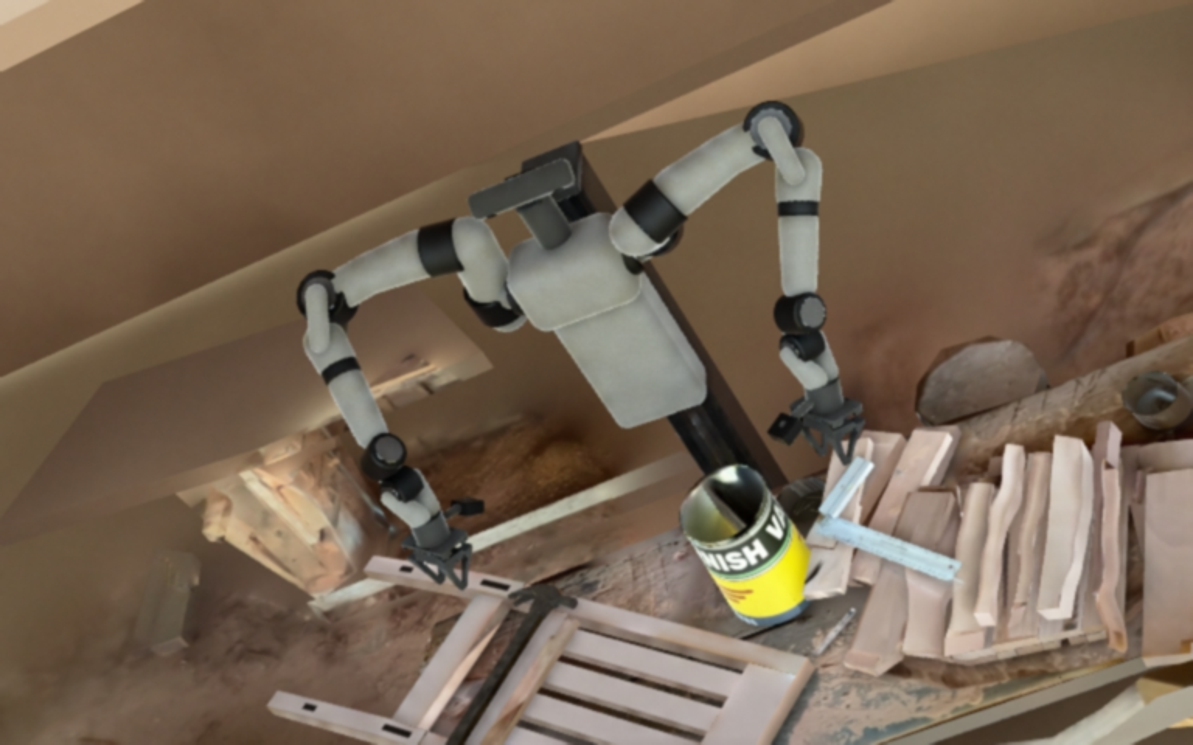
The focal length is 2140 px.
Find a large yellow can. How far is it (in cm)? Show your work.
Position in the image: (740, 523)
Endpoints: (704, 475), (795, 615)
Size in the image = sqrt((795 - 704)^2 + (615 - 475)^2) = 167 px
Physical size ≈ 26.6 cm
Depth = focal length * physical size / size in the image = 2140 * 26.6 / 167 = 340.9 cm
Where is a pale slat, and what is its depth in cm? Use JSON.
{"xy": [999, 512], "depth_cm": 324.2}
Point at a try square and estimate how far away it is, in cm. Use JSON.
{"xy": [830, 508], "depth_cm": 341.3}
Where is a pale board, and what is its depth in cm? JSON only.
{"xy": [833, 578], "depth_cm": 332.9}
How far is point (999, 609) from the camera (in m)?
3.173
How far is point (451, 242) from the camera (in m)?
3.424
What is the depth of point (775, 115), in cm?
326.1
